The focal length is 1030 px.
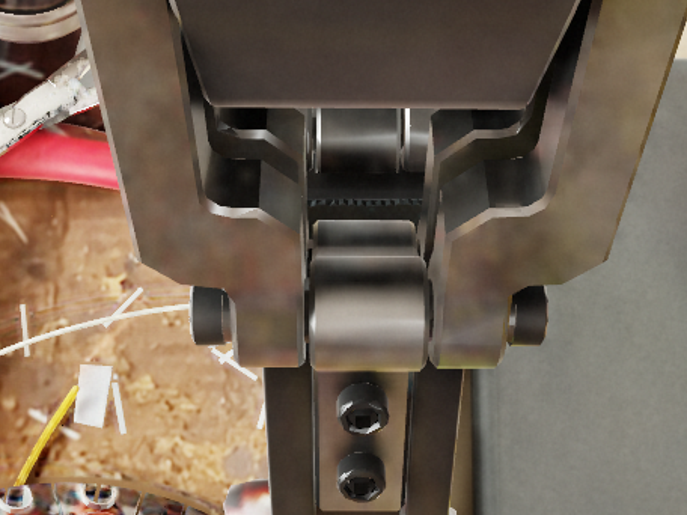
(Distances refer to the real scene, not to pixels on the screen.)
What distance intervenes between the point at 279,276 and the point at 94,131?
11.45 inches

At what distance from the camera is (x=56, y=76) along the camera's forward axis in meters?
0.359

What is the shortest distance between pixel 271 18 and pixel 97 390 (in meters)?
0.306

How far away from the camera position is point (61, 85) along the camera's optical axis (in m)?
0.358

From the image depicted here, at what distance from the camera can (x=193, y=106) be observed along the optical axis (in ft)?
0.229

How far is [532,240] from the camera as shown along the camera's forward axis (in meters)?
0.078

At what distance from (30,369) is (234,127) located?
0.292 meters

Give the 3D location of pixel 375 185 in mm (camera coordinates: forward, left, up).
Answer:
(128, -4, 9)

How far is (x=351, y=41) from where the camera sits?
0.214 ft

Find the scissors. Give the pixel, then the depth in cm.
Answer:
(62,88), 35.8 cm

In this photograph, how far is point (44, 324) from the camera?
35.8cm

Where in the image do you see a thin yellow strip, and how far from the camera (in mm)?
(45, 434), 348 mm

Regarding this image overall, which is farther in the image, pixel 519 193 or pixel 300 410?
pixel 300 410

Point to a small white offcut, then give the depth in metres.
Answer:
(92, 389), 0.352 metres

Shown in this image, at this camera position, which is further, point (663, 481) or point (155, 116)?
point (663, 481)

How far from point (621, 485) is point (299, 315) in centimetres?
84.6

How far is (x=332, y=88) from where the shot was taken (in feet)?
0.238

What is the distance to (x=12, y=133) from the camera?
0.350 metres

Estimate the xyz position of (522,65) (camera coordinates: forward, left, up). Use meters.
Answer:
(0.069, -0.012, 0.013)

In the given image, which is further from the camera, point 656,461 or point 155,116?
point 656,461
